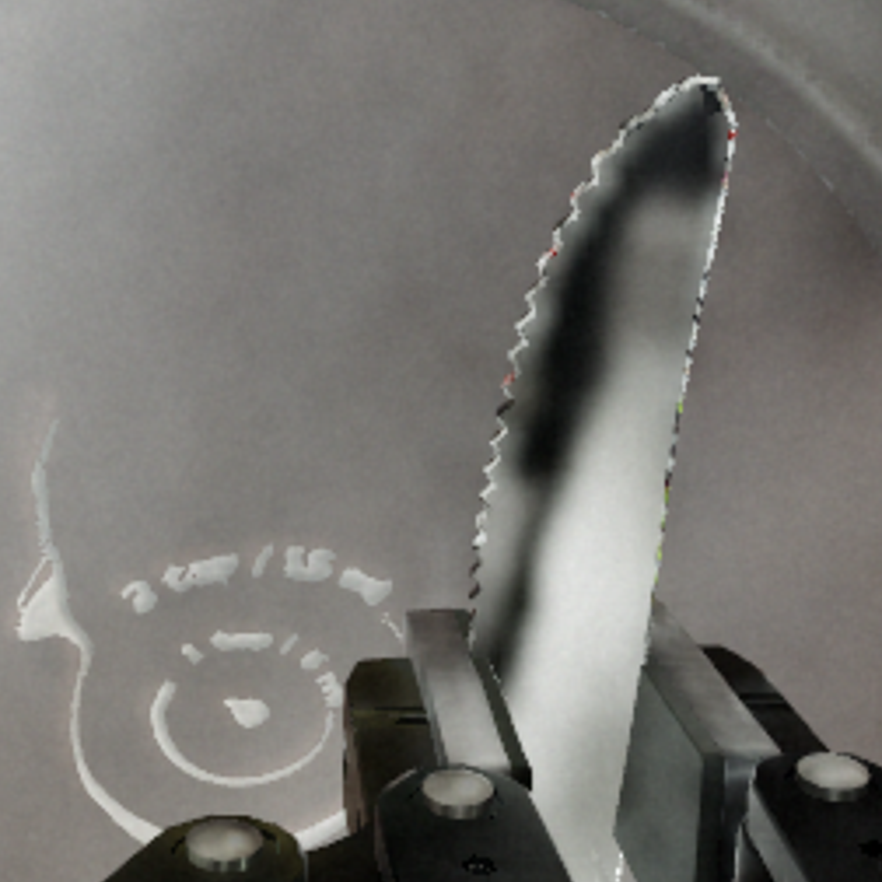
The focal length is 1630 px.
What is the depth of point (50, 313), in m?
0.221
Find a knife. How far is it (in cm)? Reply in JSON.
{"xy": [631, 316], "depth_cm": 12.7}
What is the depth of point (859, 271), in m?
0.229
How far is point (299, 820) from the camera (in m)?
0.268
